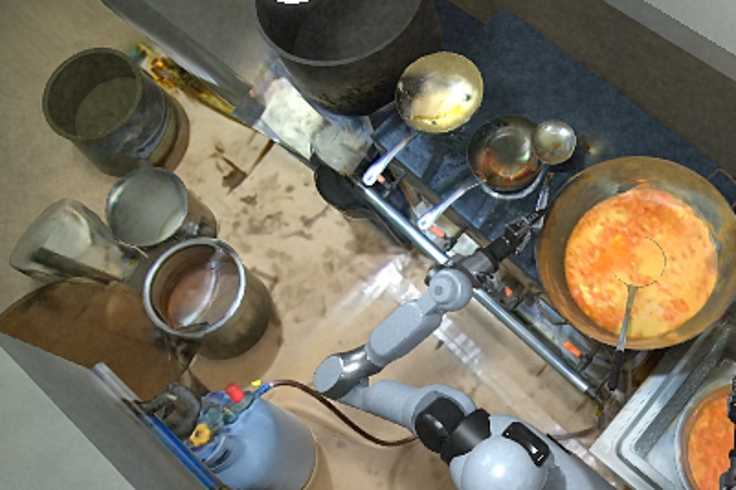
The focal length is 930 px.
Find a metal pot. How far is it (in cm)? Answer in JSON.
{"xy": [142, 133], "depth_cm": 352.1}
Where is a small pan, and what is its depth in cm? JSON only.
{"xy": [555, 144], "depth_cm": 231.6}
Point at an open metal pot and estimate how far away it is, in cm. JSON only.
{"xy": [204, 311], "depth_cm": 326.2}
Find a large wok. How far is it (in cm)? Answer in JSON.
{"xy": [579, 254], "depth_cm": 236.9}
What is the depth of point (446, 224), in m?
3.244
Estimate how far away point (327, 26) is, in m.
2.942
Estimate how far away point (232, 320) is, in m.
3.113
